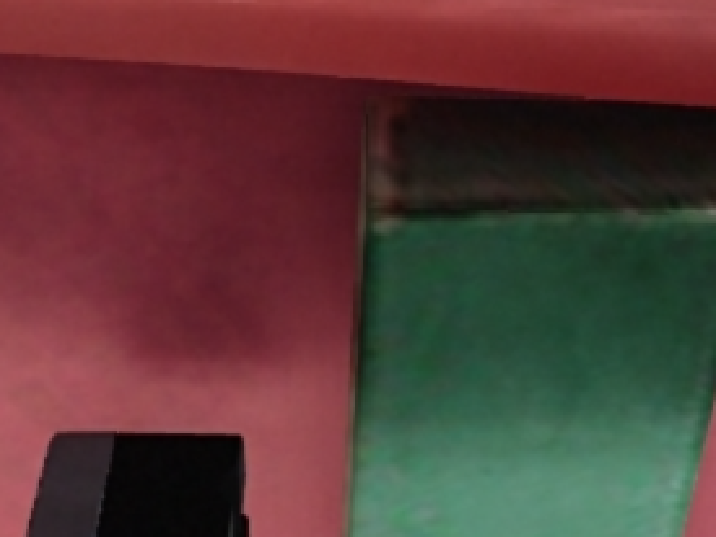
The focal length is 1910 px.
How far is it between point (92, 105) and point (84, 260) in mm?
17

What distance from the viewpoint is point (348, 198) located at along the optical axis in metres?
0.154

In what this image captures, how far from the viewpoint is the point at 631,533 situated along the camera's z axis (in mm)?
164

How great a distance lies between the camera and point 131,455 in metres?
0.145

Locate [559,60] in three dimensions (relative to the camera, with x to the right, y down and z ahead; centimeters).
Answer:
(1.3, -1.4, 12.5)

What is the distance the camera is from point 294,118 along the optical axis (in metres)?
0.148

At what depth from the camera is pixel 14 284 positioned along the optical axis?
0.528 feet

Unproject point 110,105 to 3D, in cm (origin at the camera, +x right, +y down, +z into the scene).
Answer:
(-1.9, -1.3, 14.7)

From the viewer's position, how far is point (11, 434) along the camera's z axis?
0.572 ft

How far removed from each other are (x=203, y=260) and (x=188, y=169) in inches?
0.40

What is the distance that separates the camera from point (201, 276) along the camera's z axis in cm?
16.1

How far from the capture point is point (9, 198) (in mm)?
154
